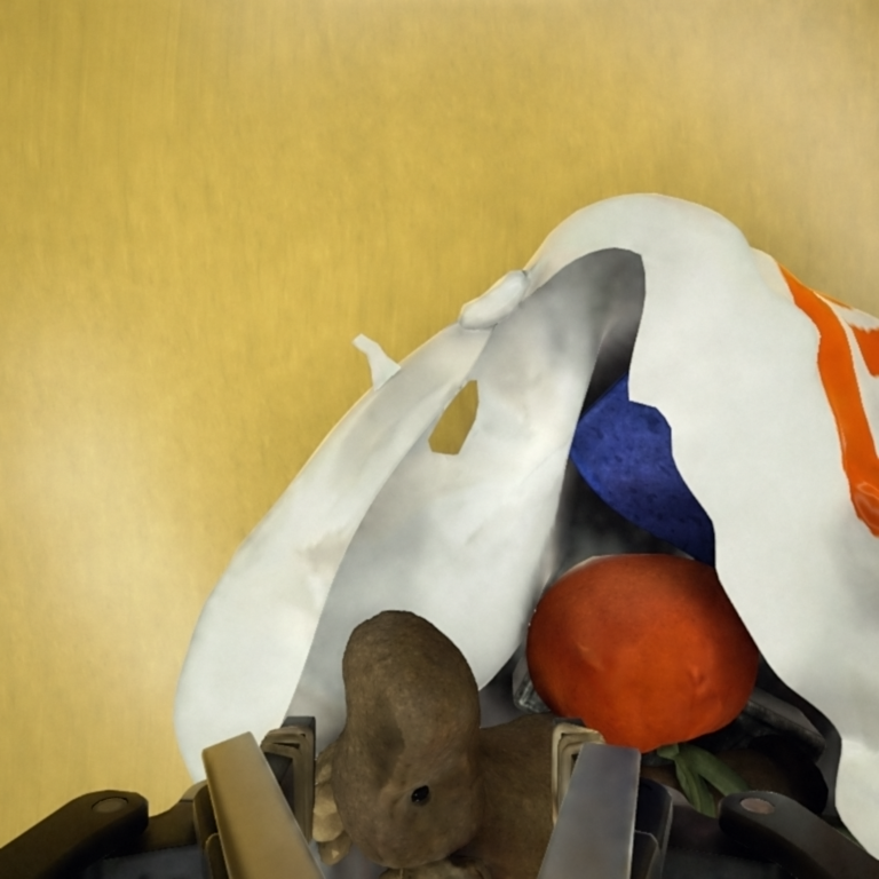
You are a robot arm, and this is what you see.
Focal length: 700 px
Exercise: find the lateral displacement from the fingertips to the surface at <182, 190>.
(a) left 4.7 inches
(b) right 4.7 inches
(a)
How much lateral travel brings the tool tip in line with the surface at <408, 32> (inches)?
Left 0.5 inches.
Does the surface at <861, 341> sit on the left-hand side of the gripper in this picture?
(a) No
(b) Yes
(a)
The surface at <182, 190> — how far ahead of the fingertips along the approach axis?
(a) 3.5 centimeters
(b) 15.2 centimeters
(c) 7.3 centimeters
(b)
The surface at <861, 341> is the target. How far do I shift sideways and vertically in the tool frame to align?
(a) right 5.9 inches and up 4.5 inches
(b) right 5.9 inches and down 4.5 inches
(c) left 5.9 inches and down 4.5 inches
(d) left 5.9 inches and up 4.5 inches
(a)
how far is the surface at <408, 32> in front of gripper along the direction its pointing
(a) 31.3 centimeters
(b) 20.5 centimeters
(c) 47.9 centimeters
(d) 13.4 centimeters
(d)
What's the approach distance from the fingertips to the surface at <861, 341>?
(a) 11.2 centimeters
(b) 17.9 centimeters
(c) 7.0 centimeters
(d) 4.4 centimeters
(c)
